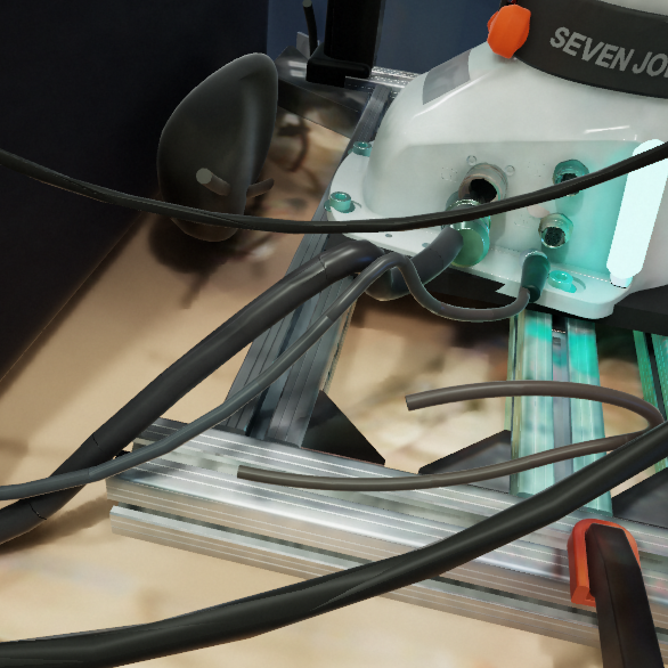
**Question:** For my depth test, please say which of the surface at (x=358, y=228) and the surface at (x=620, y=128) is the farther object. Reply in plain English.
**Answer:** The farther one is the surface at (x=620, y=128).

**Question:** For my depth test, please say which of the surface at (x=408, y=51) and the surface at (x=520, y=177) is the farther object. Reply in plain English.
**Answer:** The farther one is the surface at (x=408, y=51).

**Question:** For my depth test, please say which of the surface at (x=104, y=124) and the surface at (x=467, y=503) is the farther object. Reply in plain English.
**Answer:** The farther one is the surface at (x=104, y=124).

